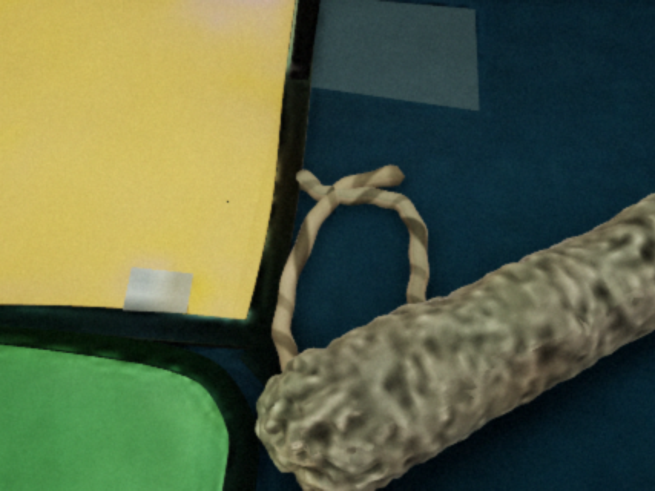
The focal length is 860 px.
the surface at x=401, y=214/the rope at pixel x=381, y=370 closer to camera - The rope at pixel x=381, y=370
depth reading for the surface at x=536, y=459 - 0.28 metres
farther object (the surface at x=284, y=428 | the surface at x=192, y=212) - The surface at x=192, y=212
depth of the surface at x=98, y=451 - 0.29 metres
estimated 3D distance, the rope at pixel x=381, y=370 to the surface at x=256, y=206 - 0.10 metres
